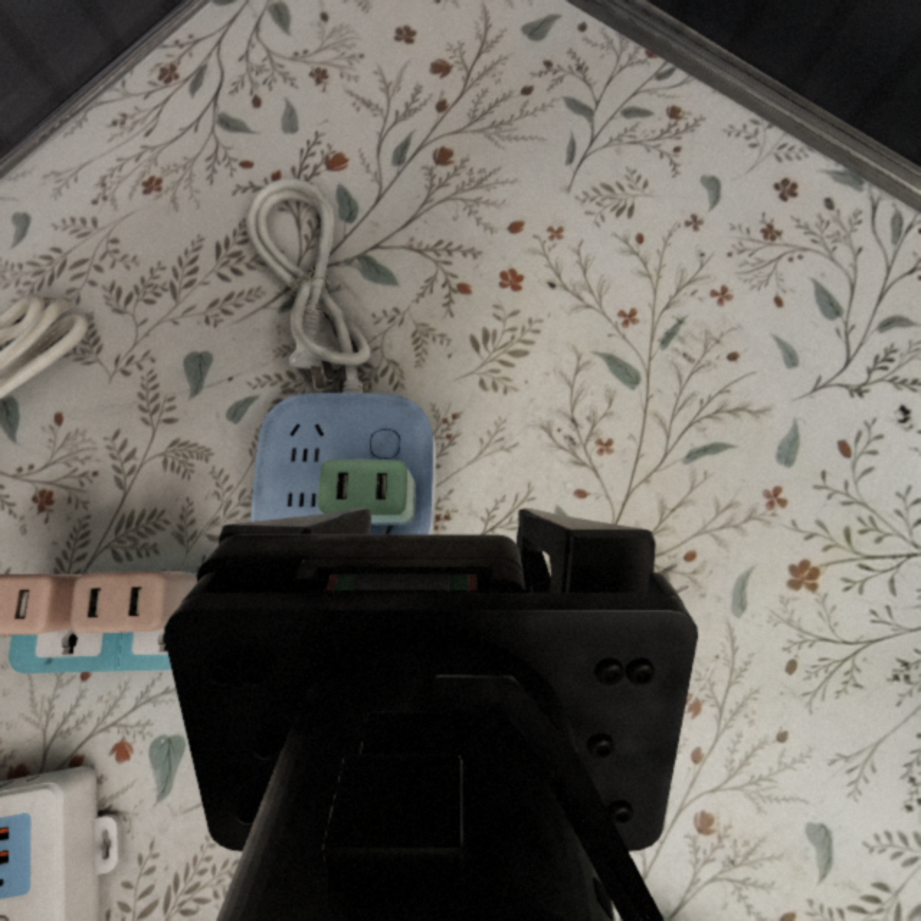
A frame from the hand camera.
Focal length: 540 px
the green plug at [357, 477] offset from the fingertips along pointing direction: 1.8 inches
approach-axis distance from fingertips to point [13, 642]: 1.7 inches
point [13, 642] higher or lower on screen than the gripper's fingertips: lower
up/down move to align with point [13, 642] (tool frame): down by 3.5 inches
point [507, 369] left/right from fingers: right by 1.4 inches
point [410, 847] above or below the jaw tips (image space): below
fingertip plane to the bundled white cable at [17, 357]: 5.9 inches
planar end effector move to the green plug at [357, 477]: left by 1.6 inches, then up by 0.1 inches
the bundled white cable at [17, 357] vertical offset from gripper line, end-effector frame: up by 1.6 inches
